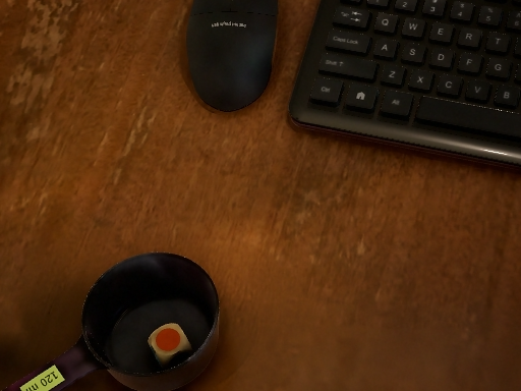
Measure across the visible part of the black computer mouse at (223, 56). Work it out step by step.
Physical size ≈ 5.9 cm
Edges: (187, 56), (274, 56)
Size in the image = 274 - 187 = 87 px
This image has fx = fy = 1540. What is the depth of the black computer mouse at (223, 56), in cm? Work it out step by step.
Distance = focal length · physical size / size in the image = 1540 · 5.9 / 87 = 104.4 cm
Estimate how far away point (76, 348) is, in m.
0.911
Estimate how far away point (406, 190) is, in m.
0.989
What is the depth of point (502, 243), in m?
0.962
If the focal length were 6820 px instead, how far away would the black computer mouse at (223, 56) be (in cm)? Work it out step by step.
Distance = focal length · physical size / size in the image = 6820 · 5.9 / 87 = 462.5 cm
